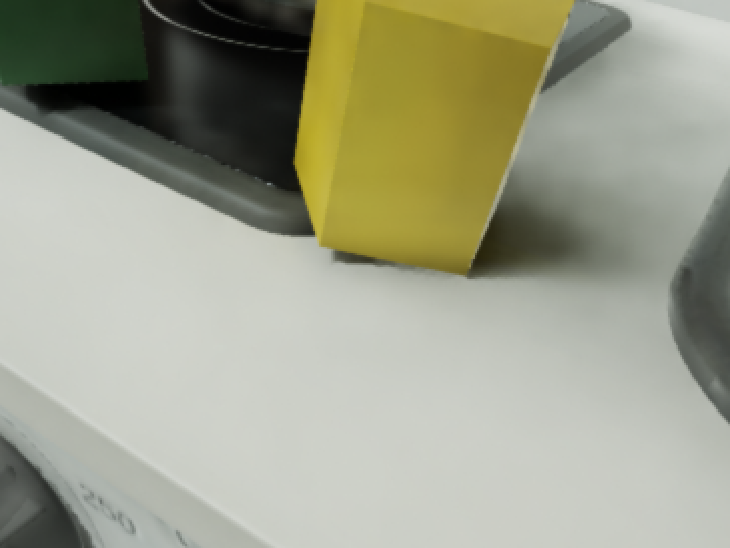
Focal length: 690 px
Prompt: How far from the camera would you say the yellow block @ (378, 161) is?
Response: 4.0 inches

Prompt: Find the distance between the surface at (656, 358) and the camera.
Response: 3.9 inches

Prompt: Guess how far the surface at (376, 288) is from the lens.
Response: 4.3 inches

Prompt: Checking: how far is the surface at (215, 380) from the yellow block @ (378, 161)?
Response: 1.5 inches

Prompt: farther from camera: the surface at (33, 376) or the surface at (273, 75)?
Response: the surface at (273, 75)

